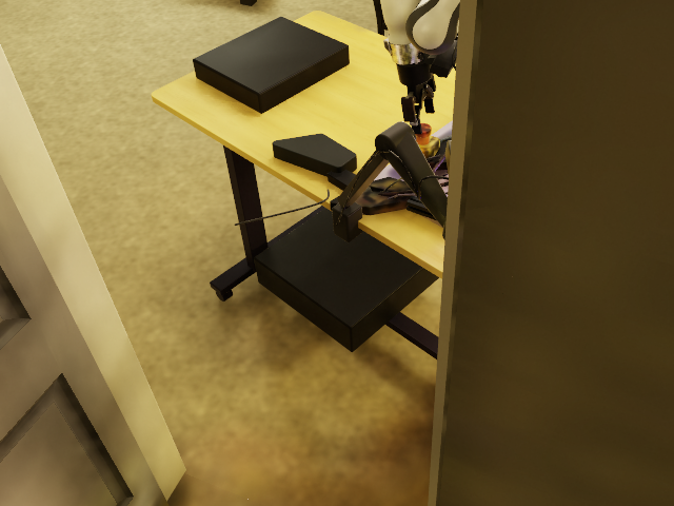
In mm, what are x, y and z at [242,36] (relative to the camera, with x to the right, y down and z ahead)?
(-284, -652, 2093)

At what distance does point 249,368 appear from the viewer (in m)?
2.426

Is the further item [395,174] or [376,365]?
[376,365]

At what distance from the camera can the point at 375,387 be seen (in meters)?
2.339

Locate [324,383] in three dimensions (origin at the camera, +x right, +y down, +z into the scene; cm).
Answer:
(-4.1, 44.2, 236.3)

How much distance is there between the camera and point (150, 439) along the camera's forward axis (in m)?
1.913

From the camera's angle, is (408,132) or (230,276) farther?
(230,276)

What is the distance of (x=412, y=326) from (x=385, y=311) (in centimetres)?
11.2

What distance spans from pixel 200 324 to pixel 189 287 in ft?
0.664

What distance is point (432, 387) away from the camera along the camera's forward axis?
2.325m

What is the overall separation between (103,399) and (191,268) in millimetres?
1199

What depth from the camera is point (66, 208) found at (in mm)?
1389

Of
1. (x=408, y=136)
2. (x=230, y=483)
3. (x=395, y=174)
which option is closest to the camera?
(x=408, y=136)

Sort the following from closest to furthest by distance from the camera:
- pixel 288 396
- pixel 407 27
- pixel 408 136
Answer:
1. pixel 408 136
2. pixel 407 27
3. pixel 288 396

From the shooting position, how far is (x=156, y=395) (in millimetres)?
2369

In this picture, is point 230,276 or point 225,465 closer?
point 225,465

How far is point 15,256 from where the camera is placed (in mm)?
1266

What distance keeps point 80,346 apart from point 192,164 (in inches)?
74.34

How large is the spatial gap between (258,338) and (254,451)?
45.1cm

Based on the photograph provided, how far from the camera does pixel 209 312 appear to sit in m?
2.621

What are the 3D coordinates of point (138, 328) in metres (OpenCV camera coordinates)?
(-0.739, 0.280, 2.586)

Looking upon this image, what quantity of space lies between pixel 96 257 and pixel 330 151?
155.4 cm

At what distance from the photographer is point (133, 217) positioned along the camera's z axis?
9.962 ft
